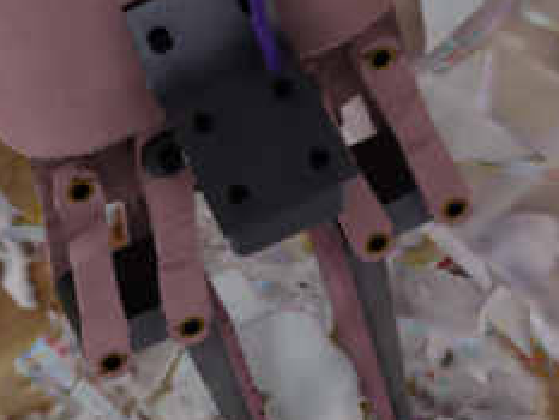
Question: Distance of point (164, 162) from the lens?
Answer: 0.391 m

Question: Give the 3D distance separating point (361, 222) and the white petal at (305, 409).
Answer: 0.073 m

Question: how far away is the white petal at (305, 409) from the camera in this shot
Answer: 0.481 m

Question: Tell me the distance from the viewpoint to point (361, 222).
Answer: 0.425 m

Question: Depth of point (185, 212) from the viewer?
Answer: 0.406 m

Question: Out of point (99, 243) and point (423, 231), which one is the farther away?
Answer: point (423, 231)

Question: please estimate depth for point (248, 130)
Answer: 0.367 m

